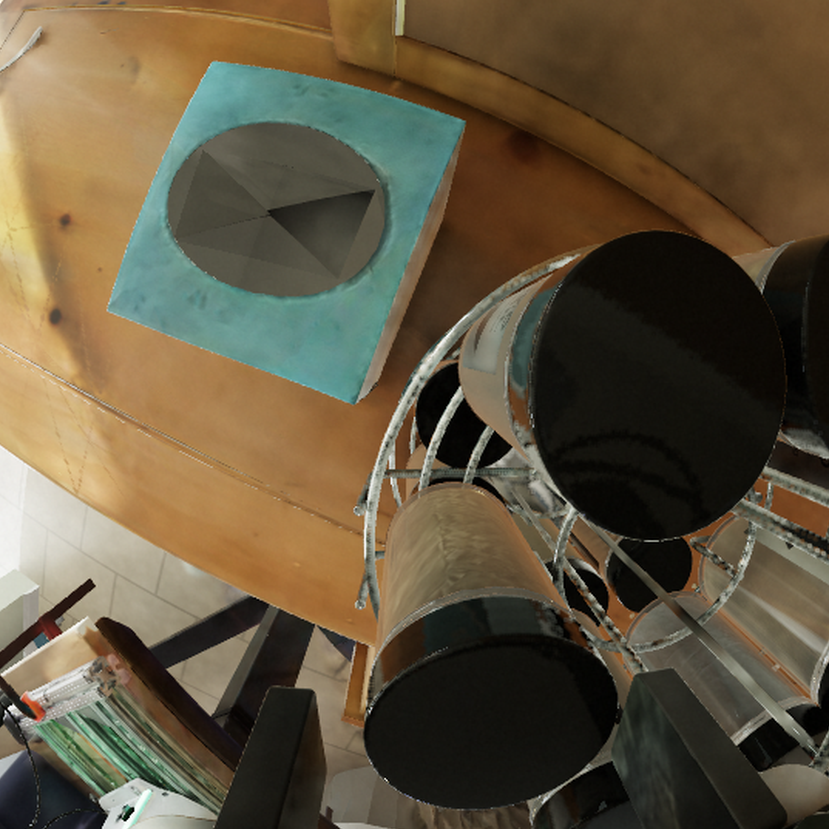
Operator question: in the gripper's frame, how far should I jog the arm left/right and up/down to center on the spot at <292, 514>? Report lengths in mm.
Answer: Left by 88 millimetres / down by 43 millimetres.
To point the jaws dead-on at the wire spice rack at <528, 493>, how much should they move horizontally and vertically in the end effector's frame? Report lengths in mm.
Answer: Right by 66 millimetres / down by 25 millimetres.
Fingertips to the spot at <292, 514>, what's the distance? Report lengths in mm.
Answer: Approximately 252 millimetres.
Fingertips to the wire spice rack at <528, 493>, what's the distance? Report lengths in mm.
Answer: Approximately 234 millimetres.
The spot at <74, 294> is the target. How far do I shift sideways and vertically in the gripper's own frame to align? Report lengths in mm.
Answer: Left by 258 millimetres / up by 118 millimetres.
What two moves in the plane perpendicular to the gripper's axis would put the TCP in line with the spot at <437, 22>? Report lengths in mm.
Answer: Right by 5 millimetres / up by 250 millimetres.
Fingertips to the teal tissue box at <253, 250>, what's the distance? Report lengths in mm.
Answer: Approximately 156 millimetres.
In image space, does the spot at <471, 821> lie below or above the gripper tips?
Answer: Below.
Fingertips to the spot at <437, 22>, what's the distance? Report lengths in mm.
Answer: Approximately 297 millimetres.
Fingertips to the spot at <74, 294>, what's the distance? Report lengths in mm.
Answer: Approximately 365 millimetres.
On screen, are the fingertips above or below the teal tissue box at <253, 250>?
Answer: Below.
